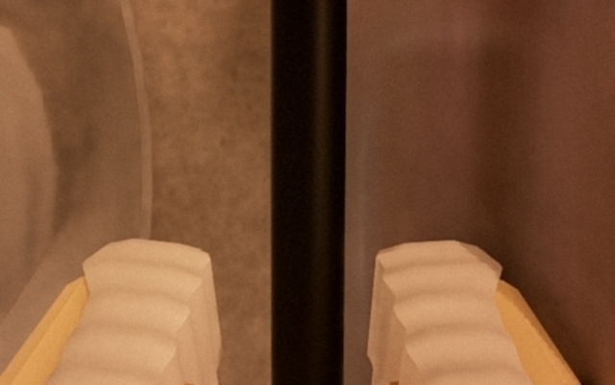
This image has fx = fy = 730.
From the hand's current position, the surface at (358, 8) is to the right.
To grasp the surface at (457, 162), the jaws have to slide right.
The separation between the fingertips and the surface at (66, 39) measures 0.430 meters.
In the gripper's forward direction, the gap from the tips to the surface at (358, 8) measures 0.087 meters.
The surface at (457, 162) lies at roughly 0.123 meters from the camera.
